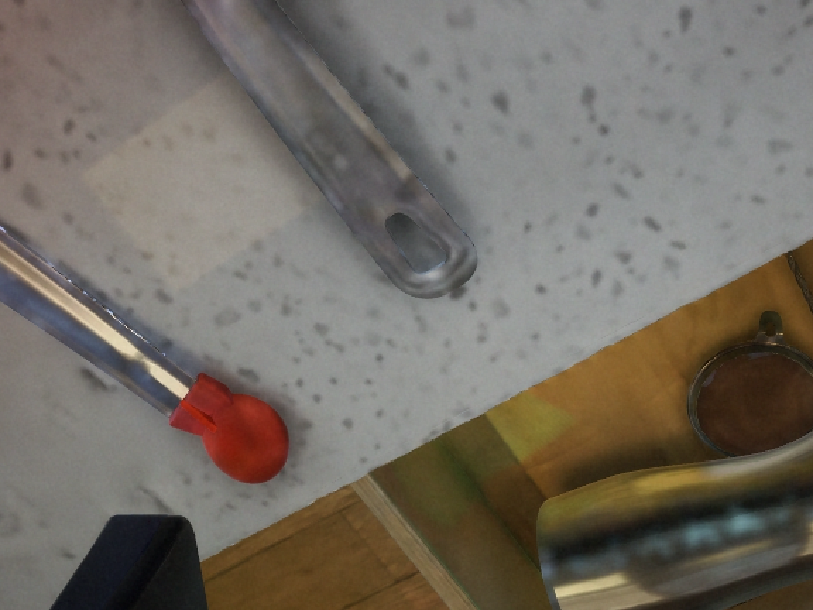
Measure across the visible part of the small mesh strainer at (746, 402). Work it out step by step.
Real size ≈ 7.5 cm
Edge pixels: (700, 438), (808, 356)
Size in the image = √((808 − 700)² + (438 − 356)²) = 136 px
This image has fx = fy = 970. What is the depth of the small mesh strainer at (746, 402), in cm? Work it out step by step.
Depth = focal length × real size ÷ size in the image = 970 × 7.5 ÷ 136 = 53.5 cm
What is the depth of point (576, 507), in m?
0.518
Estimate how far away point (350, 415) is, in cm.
21.0
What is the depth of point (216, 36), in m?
0.168
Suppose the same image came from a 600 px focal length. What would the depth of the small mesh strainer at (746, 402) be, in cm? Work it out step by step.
Depth = focal length × real size ÷ size in the image = 600 × 7.5 ÷ 136 = 33.1 cm
